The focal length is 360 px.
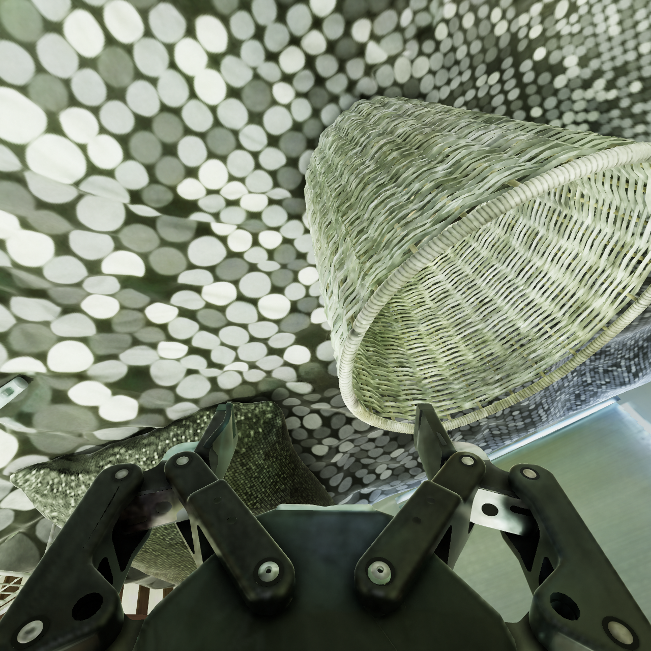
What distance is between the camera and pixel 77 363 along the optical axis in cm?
53.1

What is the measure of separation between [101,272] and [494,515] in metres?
0.47

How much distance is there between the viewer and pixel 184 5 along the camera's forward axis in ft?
1.03

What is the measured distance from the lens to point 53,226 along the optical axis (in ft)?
1.31

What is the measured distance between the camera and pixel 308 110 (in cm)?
38.5

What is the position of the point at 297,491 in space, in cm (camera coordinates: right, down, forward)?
(-6.0, 35.4, 76.6)

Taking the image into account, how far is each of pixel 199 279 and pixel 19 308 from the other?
0.734 feet

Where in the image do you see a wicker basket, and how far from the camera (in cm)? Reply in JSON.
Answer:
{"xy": [375, 153], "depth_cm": 28.9}

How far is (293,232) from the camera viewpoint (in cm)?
45.9

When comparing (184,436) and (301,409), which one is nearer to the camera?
(184,436)

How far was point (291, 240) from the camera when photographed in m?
0.47

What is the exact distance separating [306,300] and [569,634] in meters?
0.48

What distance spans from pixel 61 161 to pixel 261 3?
23.5 centimetres

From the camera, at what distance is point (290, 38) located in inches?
13.02

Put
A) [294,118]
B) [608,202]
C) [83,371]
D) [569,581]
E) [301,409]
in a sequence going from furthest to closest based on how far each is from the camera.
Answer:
[301,409]
[83,371]
[294,118]
[608,202]
[569,581]

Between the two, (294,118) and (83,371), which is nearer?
(294,118)

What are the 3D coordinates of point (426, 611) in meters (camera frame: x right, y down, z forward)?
(0.023, 0.065, 0.081)

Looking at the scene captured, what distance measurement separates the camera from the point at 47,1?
0.940 feet

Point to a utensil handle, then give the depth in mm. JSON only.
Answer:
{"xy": [16, 386], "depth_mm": 510}
